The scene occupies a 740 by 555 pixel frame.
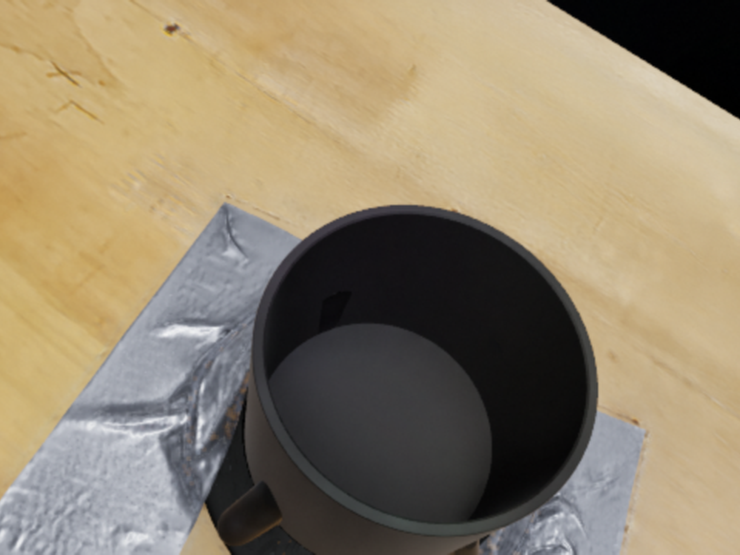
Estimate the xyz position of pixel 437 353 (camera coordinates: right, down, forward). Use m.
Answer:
(0.022, 0.025, 0.215)

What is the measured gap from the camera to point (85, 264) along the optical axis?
8.31 inches

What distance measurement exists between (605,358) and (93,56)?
22.3 centimetres

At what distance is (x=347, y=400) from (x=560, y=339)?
7.1 cm

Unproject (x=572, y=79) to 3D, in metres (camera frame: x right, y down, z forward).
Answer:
(0.094, -0.092, 0.302)

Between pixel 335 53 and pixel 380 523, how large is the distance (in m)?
0.21

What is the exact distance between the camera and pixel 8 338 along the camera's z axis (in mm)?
195

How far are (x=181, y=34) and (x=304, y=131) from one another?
6.8 cm

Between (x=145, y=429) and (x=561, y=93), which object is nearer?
(x=145, y=429)

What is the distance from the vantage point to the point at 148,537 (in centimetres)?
17.6

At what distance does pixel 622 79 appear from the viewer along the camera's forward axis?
1.013ft

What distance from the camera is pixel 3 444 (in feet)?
0.59

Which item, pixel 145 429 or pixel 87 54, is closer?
pixel 145 429

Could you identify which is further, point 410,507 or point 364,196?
point 364,196

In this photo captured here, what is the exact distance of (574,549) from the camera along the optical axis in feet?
0.64

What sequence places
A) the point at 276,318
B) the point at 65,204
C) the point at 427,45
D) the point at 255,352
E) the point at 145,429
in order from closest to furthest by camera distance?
the point at 255,352 < the point at 276,318 < the point at 145,429 < the point at 65,204 < the point at 427,45

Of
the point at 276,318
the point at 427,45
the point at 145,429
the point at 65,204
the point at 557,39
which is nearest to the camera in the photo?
the point at 276,318

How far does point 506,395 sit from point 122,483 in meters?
0.11

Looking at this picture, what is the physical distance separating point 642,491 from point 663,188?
13.3cm

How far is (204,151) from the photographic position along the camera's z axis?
241 mm

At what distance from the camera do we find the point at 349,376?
0.673 ft

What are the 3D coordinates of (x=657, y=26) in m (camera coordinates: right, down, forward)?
(0.228, -0.199, 0.513)

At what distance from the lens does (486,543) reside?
182mm
